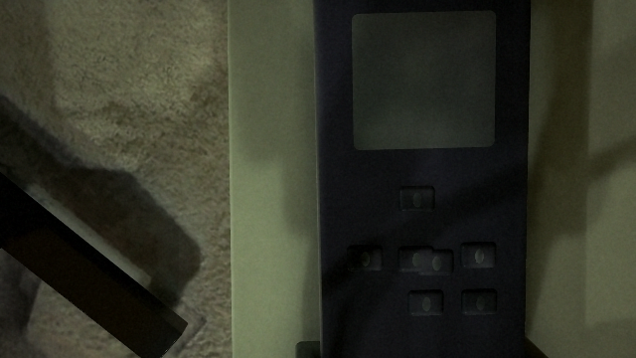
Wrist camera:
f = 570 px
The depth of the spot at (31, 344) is 36.4 in.
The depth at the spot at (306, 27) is 6.0 in.
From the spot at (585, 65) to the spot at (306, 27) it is 3.0 in.
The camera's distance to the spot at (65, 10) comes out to 34.2 in.
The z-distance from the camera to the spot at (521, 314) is 5.4 in.
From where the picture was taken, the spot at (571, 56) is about 6.1 in away.
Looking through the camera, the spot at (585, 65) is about 6.1 in away.
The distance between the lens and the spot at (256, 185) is 6.2 in.
